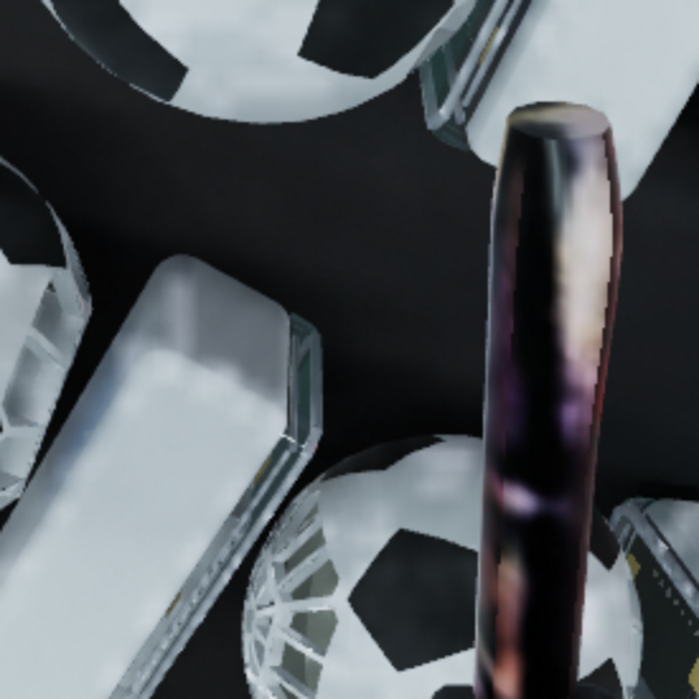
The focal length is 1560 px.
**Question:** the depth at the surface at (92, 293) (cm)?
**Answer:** 26.0

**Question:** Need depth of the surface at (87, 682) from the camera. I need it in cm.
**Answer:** 24.0

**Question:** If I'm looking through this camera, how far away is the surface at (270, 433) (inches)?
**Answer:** 8.8

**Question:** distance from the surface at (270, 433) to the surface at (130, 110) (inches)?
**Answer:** 2.3

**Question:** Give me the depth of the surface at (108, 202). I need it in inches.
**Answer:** 10.0

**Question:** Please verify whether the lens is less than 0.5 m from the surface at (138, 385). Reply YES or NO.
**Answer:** YES

